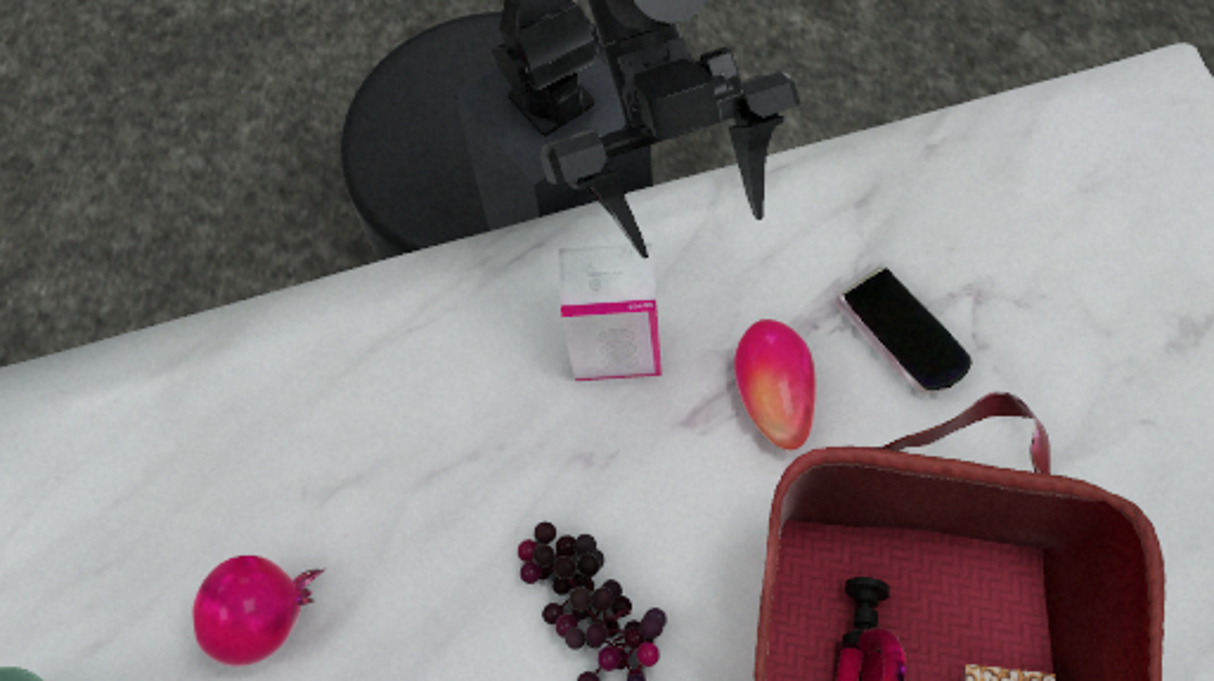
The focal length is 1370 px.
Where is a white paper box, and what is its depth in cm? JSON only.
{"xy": [614, 308], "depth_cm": 109.3}
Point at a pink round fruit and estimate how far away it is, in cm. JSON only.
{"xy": [230, 594], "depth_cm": 103.3}
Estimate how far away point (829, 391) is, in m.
1.180
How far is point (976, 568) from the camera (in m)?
1.084
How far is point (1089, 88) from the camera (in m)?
1.339
